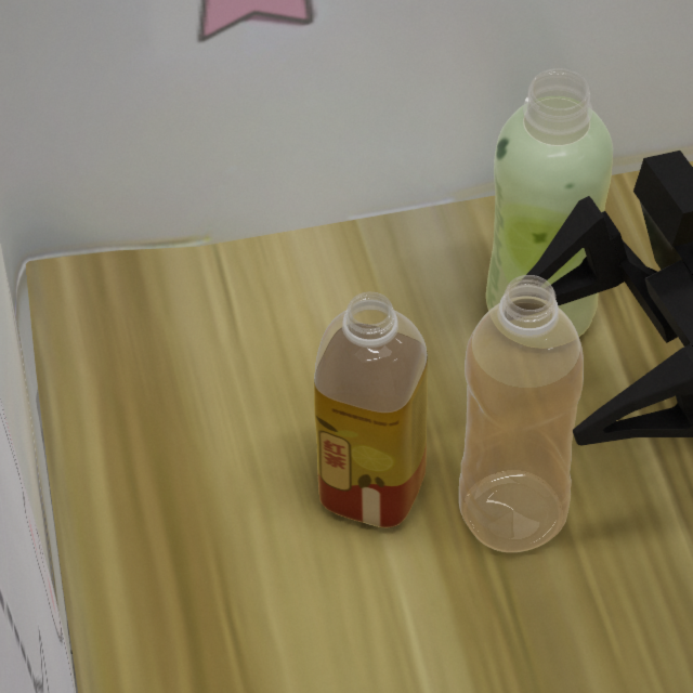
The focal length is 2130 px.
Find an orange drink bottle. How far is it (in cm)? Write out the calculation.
Location: (502, 512)
Opposite edges: (466, 411), (576, 416)
Size in the image = √((576 - 466)² + (416 - 411)²) = 110 px
Real size ≈ 6.2 cm
Depth = focal length × real size / size in the image = 2130 × 6.2 / 110 = 120.1 cm
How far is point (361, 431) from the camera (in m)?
1.192
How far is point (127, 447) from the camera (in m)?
1.309
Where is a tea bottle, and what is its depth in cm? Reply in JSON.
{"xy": [374, 383], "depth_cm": 115.8}
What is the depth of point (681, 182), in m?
1.090
